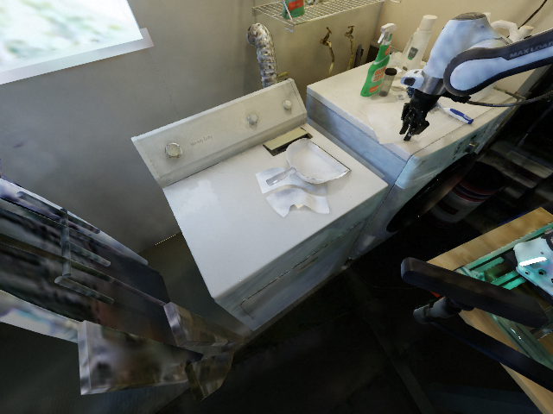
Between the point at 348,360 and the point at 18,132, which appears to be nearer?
the point at 18,132

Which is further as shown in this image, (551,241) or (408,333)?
(408,333)

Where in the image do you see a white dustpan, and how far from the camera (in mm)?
(301, 150), 953 mm

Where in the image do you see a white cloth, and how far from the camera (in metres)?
(292, 195), 0.800 metres

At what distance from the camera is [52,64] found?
80.1 centimetres

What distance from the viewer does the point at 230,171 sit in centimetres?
91.1

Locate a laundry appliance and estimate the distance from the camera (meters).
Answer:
(278,290), 0.967 meters

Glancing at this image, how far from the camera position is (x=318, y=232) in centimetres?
73.9

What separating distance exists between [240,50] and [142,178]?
90.8cm

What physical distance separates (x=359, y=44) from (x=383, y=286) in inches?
64.32

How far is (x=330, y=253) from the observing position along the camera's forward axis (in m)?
1.03

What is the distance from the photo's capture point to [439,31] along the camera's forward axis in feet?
3.89

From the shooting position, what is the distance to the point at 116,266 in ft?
3.16

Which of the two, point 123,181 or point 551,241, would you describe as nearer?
point 551,241

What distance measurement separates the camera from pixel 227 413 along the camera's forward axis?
3.807 feet

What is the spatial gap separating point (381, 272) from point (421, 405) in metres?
0.70

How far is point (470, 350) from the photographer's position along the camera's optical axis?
4.176ft

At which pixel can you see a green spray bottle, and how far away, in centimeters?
[377,70], 93.9 centimeters

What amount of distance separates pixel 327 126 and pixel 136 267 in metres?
1.25

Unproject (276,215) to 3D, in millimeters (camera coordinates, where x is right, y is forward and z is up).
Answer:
(2, 772, -29)

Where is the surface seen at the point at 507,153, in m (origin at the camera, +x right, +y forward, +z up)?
(1.429, 1.338, 0.334)
